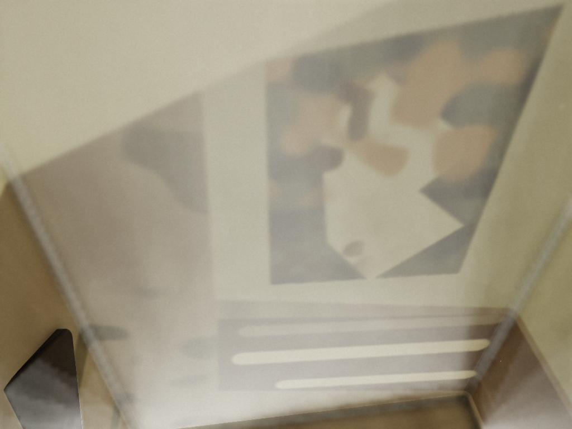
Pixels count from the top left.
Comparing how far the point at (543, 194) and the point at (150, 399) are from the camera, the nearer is the point at (543, 194).
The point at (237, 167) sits five centimetres from the camera.
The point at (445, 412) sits ten centimetres from the camera.
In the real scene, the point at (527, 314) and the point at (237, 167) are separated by five centimetres, point to point.
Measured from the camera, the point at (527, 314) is eight centimetres away.
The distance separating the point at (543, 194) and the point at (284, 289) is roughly four centimetres.
